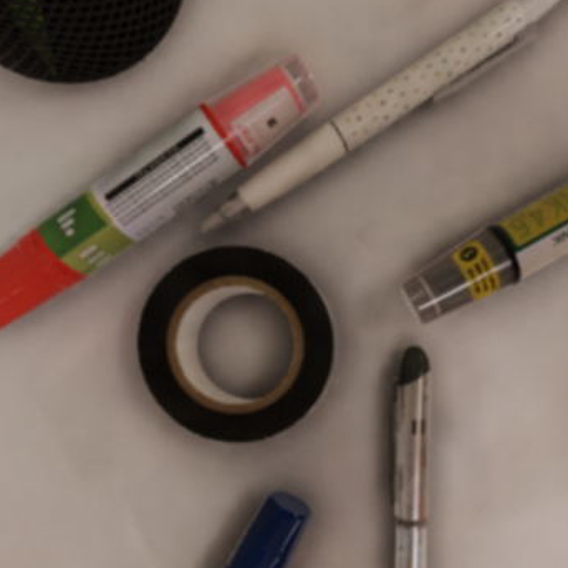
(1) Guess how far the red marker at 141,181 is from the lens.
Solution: ~16 centimetres.
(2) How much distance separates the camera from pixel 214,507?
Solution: ~15 centimetres.
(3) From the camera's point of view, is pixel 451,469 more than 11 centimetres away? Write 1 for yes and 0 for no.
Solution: 1
